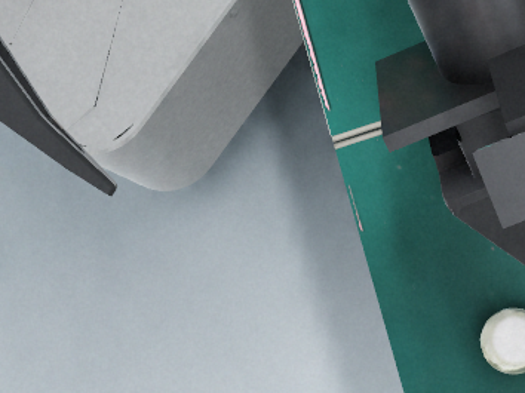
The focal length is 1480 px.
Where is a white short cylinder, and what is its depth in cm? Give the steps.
Location: (524, 343)
Edge pixels: (516, 308), (516, 373)
Size in pixels = 373 - 308 = 65 px
True size ≈ 2.4 cm
Distance = focal length × true size / size in pixels = 1480 × 2.4 / 65 = 54.6 cm
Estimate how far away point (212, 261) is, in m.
1.368
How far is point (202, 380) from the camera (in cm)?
134.4
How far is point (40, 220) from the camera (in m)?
1.405
